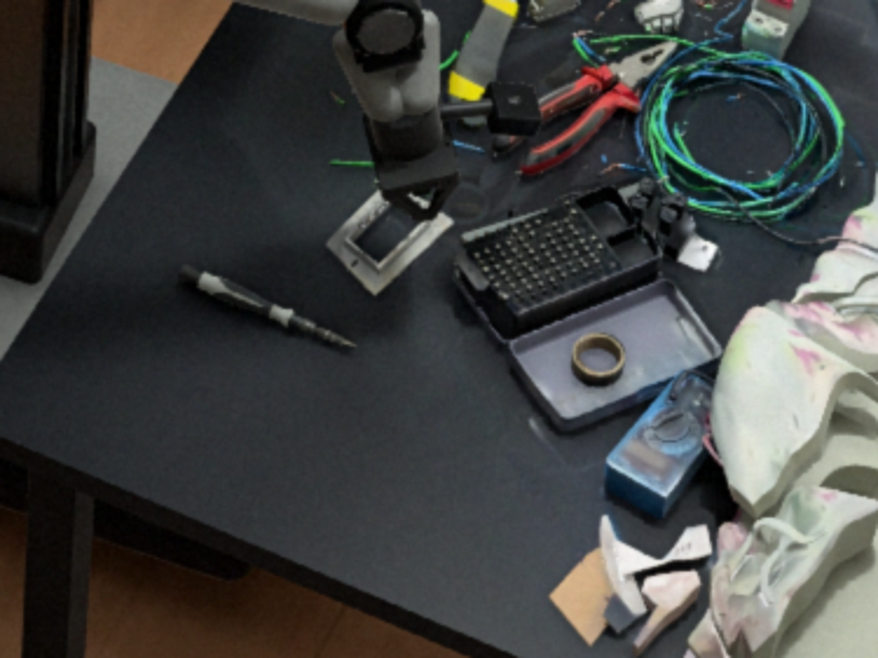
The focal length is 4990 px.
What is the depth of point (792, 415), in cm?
407.7
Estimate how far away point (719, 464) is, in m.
4.141
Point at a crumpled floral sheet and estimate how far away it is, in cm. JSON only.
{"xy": [876, 415], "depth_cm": 416.9}
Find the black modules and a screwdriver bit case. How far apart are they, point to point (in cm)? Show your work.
Black modules: pixel (670, 240), depth ≈ 425.8 cm
Screwdriver bit case: pixel (673, 331), depth ≈ 421.7 cm
Difference in the image plane ≈ 7.7 cm
Depth difference = 425.8 - 421.7 = 4.1 cm
Straight-line distance = √(difference in the image plane² + depth difference²) = √(7.7² + 4.1²) = 8.7 cm
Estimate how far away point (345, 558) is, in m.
4.037
